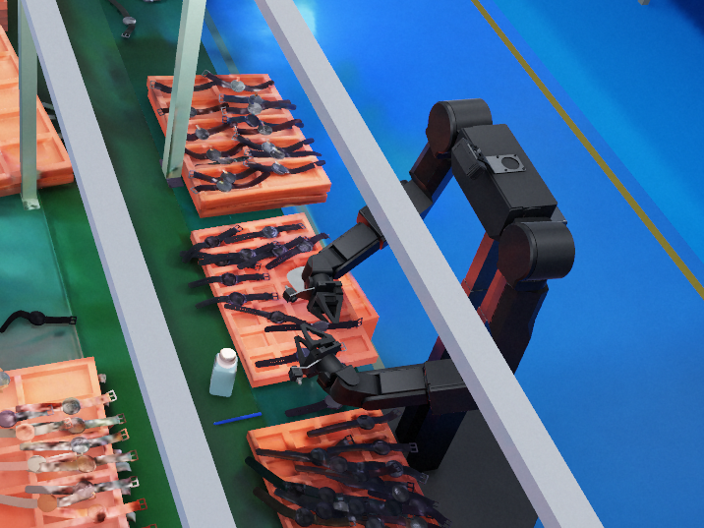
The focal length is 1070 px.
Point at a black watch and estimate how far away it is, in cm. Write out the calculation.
Pixel: (380, 450)
Opposite edges: (327, 447), (416, 447)
Span in pixels = 416 - 327 = 89 px
Real span ≈ 21.6 cm
Depth = focal length · real span / span in pixels = 1070 · 21.6 / 89 = 259.7 cm
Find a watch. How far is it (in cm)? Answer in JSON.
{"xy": [5, 421], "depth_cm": 239.6}
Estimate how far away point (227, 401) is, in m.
2.60
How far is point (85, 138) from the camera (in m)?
1.90
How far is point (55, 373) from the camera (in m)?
2.54
